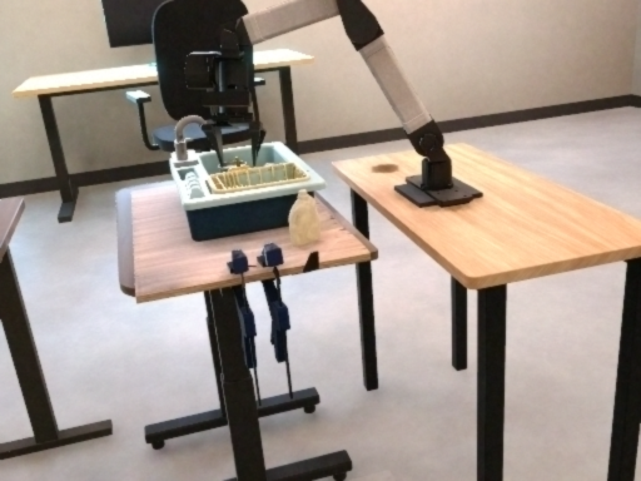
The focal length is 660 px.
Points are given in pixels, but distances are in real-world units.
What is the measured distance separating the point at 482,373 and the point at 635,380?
308mm

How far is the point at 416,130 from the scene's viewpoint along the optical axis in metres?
1.33

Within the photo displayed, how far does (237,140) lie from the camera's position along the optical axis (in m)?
3.28

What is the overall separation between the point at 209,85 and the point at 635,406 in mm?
1016

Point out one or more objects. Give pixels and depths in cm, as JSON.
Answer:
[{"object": "yellow dish rack", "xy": [218, 189], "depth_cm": 120.6}, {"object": "white bottle", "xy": [306, 231], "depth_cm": 115.3}, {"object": "blue clamp", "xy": [267, 257], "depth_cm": 103.7}]

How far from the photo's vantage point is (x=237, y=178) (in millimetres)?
1316

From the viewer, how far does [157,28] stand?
9.515 ft

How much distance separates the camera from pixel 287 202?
1233 mm

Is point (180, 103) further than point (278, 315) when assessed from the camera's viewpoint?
Yes

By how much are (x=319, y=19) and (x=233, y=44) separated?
17.2 cm

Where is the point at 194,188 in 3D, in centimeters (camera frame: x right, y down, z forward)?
(-22.6, -9.3, 119.1)

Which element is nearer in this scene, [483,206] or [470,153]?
[483,206]

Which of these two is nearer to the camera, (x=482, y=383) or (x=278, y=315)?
(x=278, y=315)

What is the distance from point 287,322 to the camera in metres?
1.08

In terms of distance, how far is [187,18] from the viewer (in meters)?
2.94

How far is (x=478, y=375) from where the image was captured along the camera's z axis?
3.765 ft

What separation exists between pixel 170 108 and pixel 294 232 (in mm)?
2133

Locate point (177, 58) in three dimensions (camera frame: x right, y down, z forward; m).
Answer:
(-0.646, -0.821, 2.995)
